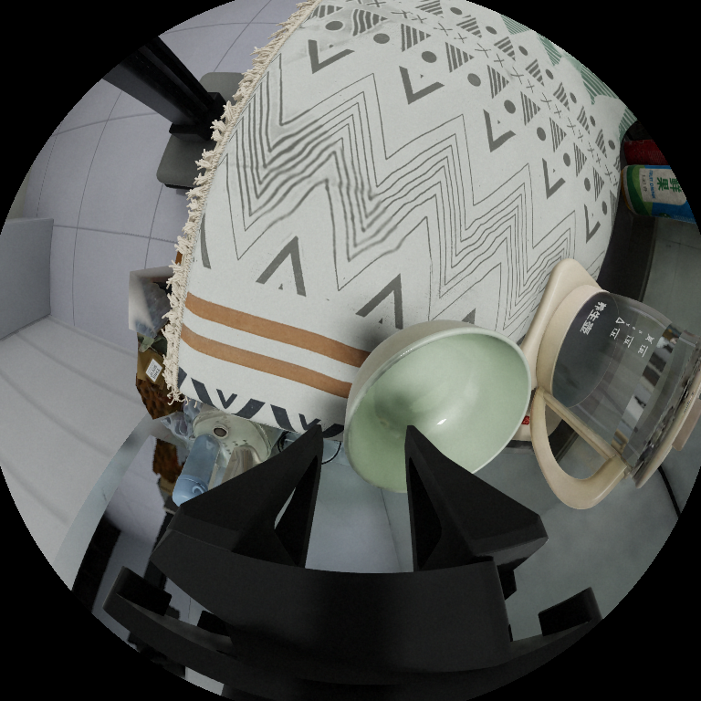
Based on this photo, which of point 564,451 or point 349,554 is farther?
point 349,554

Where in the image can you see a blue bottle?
(202, 452)

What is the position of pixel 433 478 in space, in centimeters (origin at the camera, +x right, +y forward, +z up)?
(2.4, 6.4, -3.7)

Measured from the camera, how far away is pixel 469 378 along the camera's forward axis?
219mm

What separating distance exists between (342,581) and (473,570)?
0.076 ft

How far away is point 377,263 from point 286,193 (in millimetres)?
85

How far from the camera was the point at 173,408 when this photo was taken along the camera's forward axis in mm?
685

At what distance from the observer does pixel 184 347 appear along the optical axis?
19.3 cm

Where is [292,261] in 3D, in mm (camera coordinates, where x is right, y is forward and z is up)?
(-43, 176, 66)

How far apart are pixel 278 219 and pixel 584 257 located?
323 millimetres

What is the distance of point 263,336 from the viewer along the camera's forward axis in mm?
197

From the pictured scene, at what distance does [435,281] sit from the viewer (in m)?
0.192

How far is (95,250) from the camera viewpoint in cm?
73.2

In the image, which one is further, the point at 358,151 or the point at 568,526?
the point at 568,526

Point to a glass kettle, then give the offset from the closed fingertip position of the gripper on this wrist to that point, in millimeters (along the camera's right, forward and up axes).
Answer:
(590, 338), offset (195, 32, 50)

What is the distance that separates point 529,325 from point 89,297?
66.63 inches

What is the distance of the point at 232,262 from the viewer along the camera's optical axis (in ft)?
0.560

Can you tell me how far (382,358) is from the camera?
14.7 centimetres

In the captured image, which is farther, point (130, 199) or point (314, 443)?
point (130, 199)
